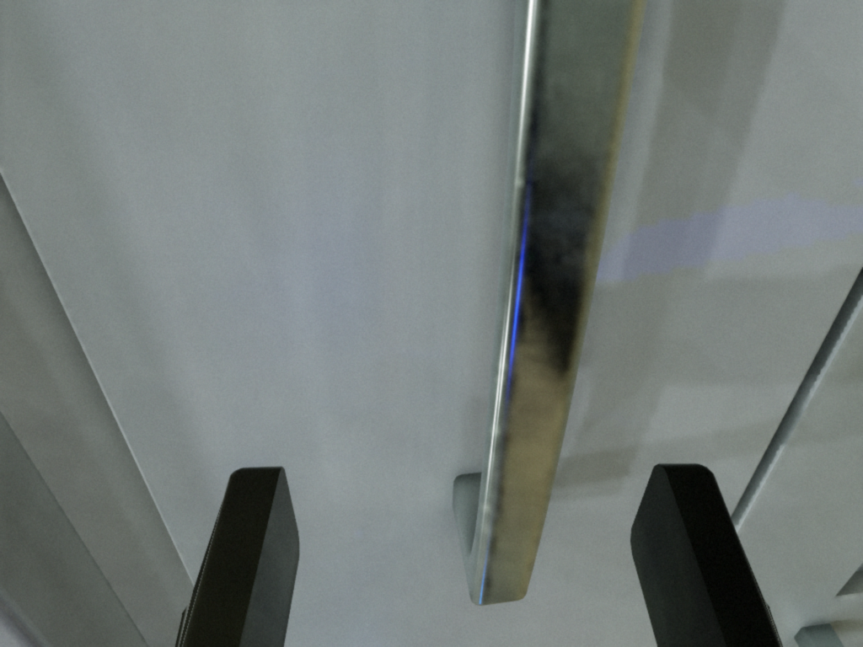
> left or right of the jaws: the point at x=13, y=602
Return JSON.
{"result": "left"}
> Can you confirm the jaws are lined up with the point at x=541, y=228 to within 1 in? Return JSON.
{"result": false}
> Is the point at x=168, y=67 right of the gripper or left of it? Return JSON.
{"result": "left"}
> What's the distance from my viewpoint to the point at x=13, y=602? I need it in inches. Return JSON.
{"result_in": 6.0}
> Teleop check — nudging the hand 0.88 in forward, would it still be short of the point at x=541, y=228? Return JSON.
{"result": false}
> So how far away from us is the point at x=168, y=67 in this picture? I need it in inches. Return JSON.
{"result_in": 3.7}
